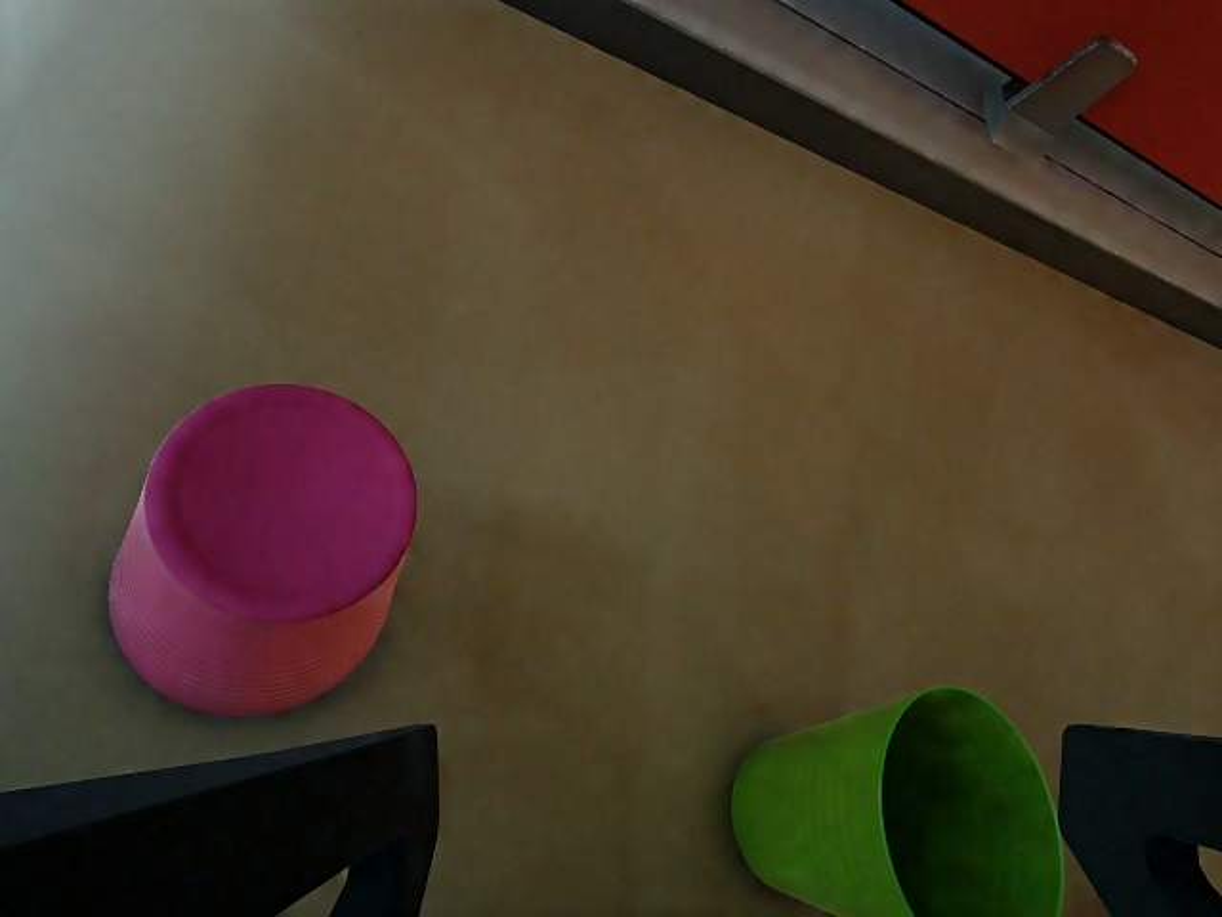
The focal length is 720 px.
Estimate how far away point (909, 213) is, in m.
0.489
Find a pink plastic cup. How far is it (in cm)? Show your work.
Location: (272, 480)
Edges: (137, 503), (391, 599)
Span in the image = sqrt((391 - 137)**2 + (599 - 503)**2) = 272 px
Real span ~ 5.6 cm
Depth = focal length * real span / span in the image = 720 * 5.6 / 272 = 14.8 cm
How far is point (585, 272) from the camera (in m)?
0.327
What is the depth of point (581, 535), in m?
0.276
